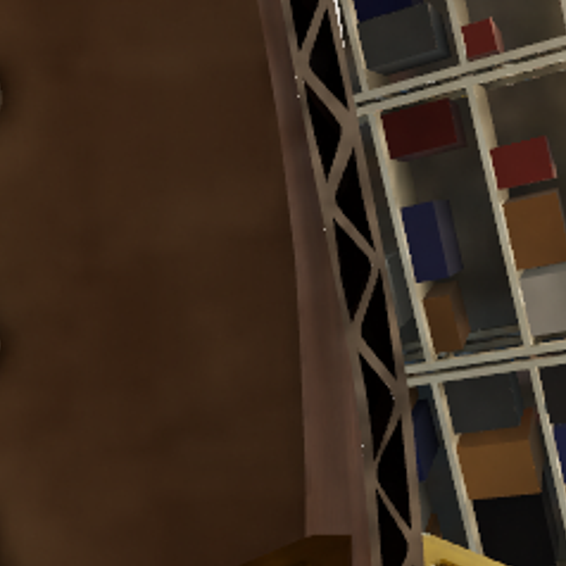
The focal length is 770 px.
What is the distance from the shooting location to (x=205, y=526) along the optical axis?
38.1cm

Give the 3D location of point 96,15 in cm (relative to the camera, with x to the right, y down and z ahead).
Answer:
(-8.9, -12.8, 37.1)

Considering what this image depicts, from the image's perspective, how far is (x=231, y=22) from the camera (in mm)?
367

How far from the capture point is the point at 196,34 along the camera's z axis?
14.50 inches

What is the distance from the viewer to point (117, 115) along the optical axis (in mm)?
373

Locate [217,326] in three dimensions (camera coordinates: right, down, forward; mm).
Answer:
(-31, 21, 375)

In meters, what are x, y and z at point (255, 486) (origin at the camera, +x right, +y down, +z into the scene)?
(-0.012, 0.097, 0.378)

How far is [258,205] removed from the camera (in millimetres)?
371

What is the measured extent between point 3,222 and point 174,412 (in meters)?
0.123

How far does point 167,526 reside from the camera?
0.383 metres

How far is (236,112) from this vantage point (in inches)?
14.52

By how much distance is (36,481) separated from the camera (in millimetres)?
386

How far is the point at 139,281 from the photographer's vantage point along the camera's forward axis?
0.377m

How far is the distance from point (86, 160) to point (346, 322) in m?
0.351
